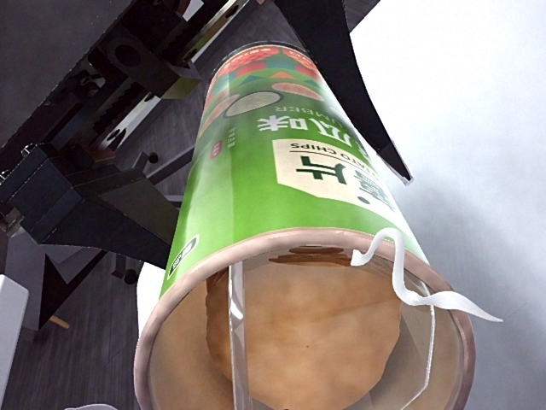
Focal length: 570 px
The point at (x=150, y=12) lies at roughly 0.181 m from the camera.
The picture puts the point at (x=284, y=167) at a depth of 0.132 m.
A straight line from the point at (x=150, y=12) to the point at (x=5, y=21) would be 0.082 m long.
